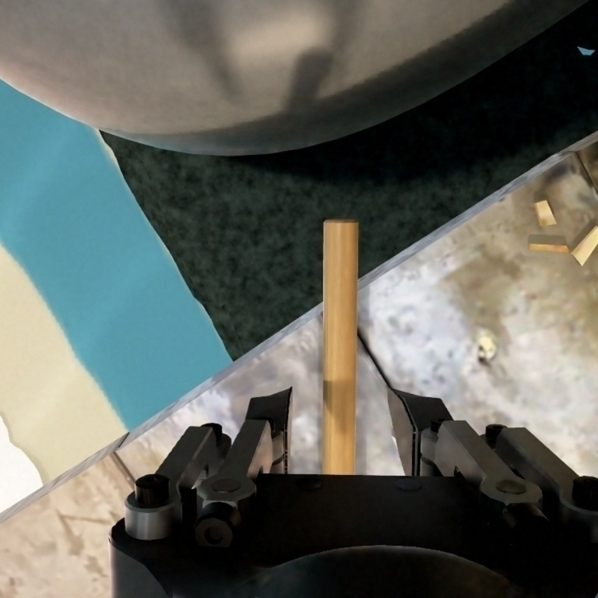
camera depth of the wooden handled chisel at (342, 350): 24.6 centimeters.
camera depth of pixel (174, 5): 25.3 centimeters.
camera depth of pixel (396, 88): 30.4 centimeters.
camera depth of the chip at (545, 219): 24.6 centimeters.
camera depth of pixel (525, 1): 28.2 centimeters.
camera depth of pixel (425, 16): 26.7 centimeters.
